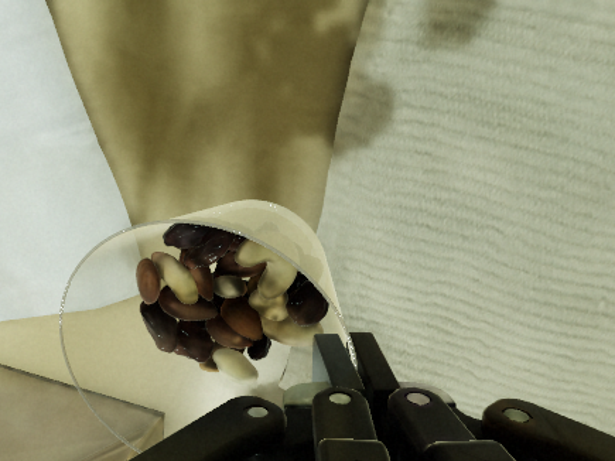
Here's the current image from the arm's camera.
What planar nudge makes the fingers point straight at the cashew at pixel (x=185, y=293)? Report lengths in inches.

About 1.9 inches left and 0.5 inches up.

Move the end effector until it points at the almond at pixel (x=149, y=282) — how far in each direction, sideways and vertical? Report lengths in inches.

It needs 2.3 inches left and 0.7 inches up.

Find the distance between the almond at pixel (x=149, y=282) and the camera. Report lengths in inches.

Roughly 7.3 inches.

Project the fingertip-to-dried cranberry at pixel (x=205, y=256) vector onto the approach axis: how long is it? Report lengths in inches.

Still 0.6 inches.

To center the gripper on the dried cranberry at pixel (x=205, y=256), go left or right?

Left, I think.

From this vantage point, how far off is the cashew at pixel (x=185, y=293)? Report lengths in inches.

About 7.5 inches.

